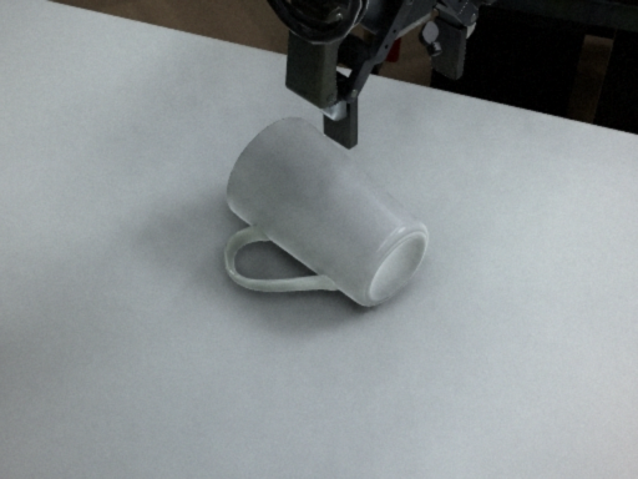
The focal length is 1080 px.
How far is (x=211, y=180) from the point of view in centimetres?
83.7

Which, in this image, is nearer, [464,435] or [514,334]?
[464,435]

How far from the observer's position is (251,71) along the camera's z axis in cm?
93.5

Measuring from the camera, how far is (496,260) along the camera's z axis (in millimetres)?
781

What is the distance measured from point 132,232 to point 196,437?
18.9 centimetres

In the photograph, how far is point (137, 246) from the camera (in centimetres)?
78.6

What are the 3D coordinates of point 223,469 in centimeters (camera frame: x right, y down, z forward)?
(-5.8, 14.0, 65.5)

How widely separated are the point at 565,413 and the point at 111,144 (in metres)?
0.414

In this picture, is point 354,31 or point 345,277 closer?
point 345,277

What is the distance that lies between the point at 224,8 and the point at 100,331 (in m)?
1.671

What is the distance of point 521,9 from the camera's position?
94.8 centimetres

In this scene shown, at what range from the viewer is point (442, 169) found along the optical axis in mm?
850

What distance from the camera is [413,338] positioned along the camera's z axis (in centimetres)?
72.9

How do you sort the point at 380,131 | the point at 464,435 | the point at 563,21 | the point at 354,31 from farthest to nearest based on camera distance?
the point at 354,31
the point at 563,21
the point at 380,131
the point at 464,435

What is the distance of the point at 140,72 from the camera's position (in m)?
0.931

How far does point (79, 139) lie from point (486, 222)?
13.06 inches

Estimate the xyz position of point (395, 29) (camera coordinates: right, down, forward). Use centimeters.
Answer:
(4.1, -11.1, 57.2)
